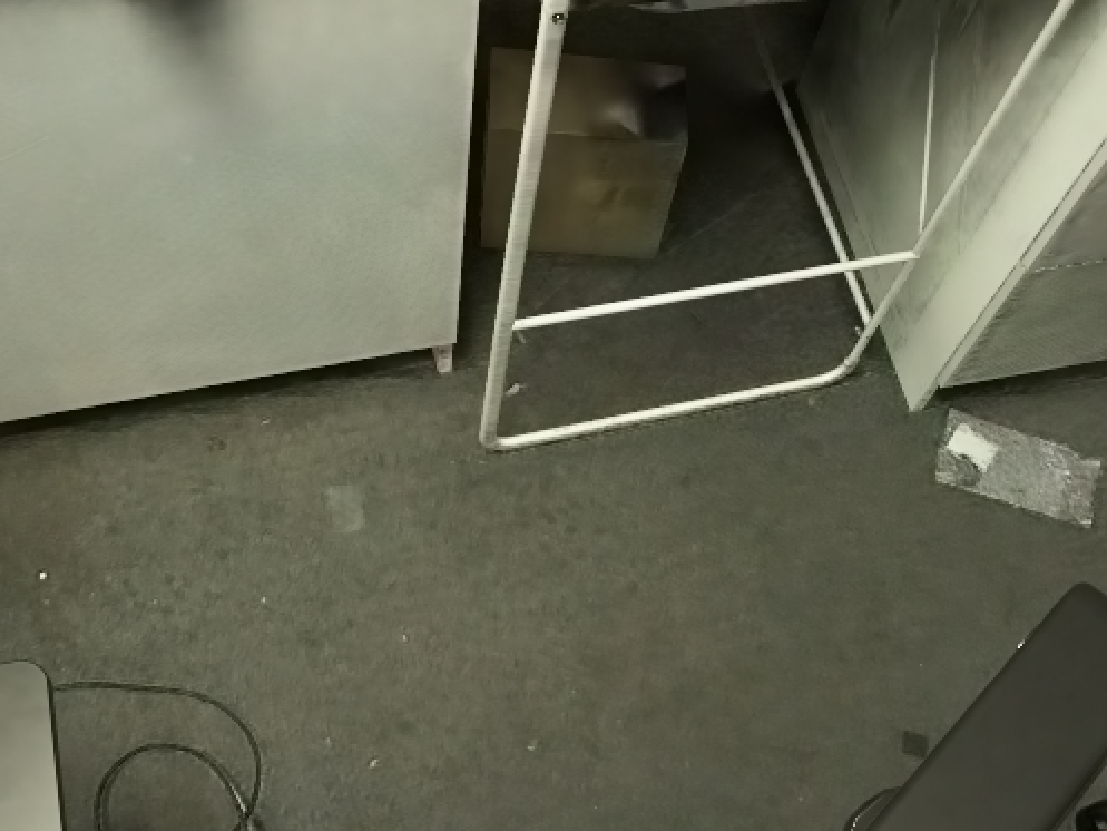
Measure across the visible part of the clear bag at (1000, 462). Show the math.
True size: about 24.7 cm
Edge pixels: (940, 442), (1095, 494)
Apparent size = sqrt((1095 - 940)^2 + (494 - 442)^2) = 163 px
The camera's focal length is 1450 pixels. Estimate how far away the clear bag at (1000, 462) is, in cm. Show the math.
Depth = focal length * true size / apparent size = 1450 * 24.7 / 163 = 219.7 cm
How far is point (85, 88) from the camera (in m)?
1.274
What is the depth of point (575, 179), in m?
1.960
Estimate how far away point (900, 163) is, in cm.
203.5
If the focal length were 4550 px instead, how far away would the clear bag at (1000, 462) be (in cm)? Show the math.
Depth = focal length * true size / apparent size = 4550 * 24.7 / 163 = 689.5 cm
